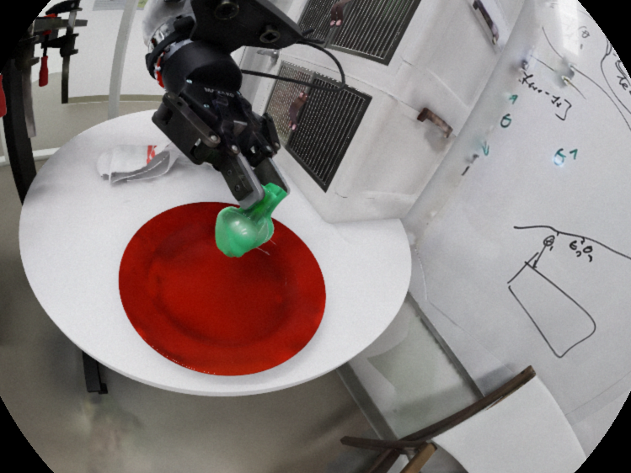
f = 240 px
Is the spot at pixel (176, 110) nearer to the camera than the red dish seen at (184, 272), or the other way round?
the spot at pixel (176, 110)
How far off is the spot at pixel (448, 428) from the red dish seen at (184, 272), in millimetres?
681 millimetres
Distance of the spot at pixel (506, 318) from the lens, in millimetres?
444 millimetres
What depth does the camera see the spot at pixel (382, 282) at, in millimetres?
413 millimetres
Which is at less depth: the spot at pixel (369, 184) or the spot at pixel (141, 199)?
the spot at pixel (141, 199)
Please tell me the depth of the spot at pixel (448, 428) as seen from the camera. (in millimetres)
412 millimetres
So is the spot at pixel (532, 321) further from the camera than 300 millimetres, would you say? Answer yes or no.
yes
